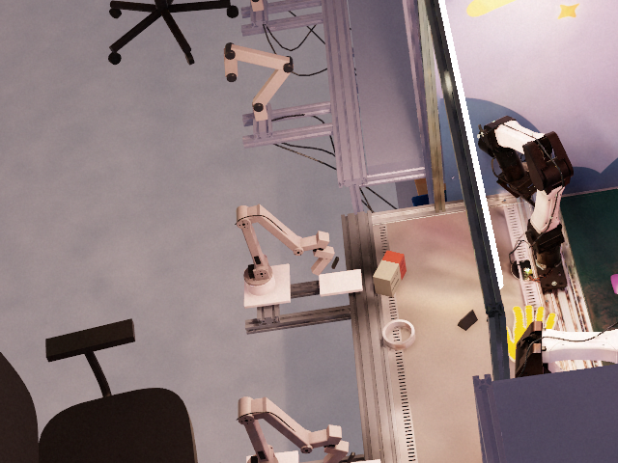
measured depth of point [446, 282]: 12 feet
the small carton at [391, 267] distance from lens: 11 feet
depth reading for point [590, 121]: 12 feet
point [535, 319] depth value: 11 feet
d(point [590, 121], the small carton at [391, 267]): 2 feet
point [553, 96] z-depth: 11 feet
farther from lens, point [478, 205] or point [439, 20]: Point [439, 20]
